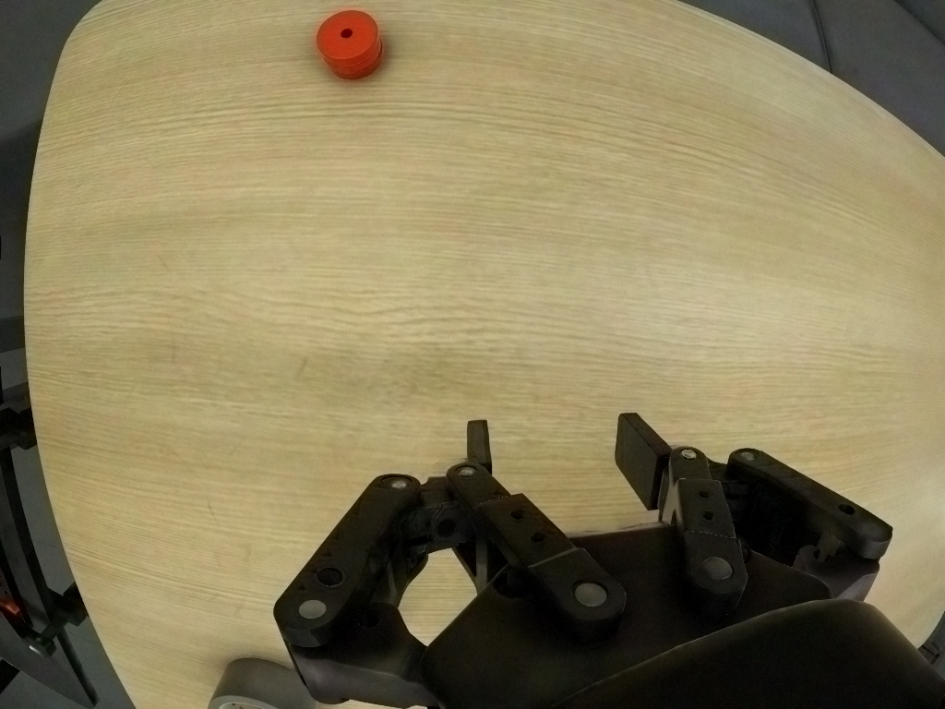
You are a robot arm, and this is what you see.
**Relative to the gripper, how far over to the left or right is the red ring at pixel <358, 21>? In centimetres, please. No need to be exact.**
9 cm left

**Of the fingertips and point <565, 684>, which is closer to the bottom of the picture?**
point <565, 684>

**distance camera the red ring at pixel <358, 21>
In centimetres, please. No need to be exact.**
approximately 20 cm

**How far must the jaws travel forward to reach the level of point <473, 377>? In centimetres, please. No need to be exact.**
approximately 10 cm

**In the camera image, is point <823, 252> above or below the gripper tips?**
above

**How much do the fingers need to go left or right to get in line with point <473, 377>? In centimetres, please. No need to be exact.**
3 cm left

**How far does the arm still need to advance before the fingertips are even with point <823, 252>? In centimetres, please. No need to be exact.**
approximately 13 cm

